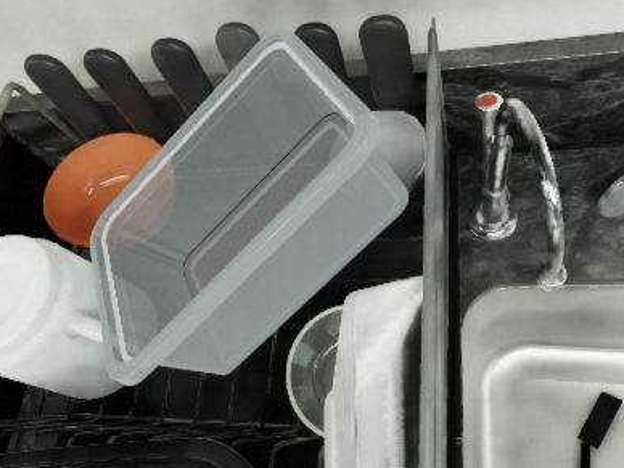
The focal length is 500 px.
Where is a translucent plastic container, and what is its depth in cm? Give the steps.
Position in the image: (336, 214)
Endpoints: (102, 344), (358, 99)
Span in the image = √((358 − 102)² + (344 − 99)²) = 354 px
Real span ≈ 17.9 cm
Depth = focal length × real span ÷ span in the image = 500 × 17.9 ÷ 354 = 25.3 cm
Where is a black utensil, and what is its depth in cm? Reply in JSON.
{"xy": [607, 415], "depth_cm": 45.3}
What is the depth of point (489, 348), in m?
0.47
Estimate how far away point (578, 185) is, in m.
0.40
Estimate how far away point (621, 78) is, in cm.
33.6
